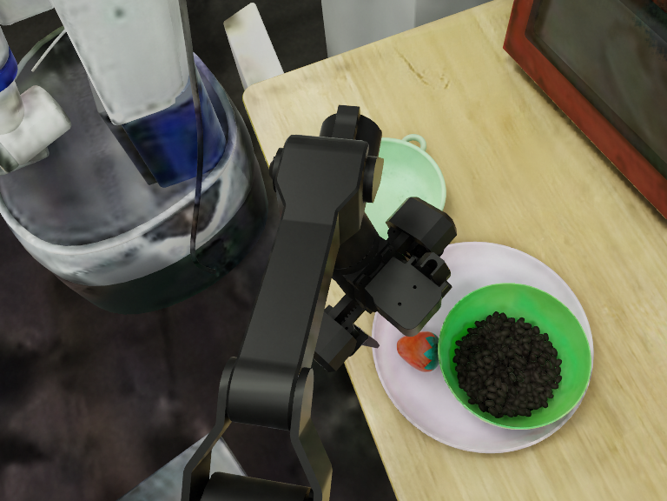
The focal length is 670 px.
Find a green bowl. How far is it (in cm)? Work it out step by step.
Pixel: (538, 303)
Edges: (438, 356), (591, 356)
Apparent size = 591 - 438 = 153 px
Physical size ≈ 15.7 cm
Distance = focal length × physical size / apparent size = 670 × 15.7 / 153 = 68.8 cm
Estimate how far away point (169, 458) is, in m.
1.560
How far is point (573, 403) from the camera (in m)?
0.671
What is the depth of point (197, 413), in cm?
160.0
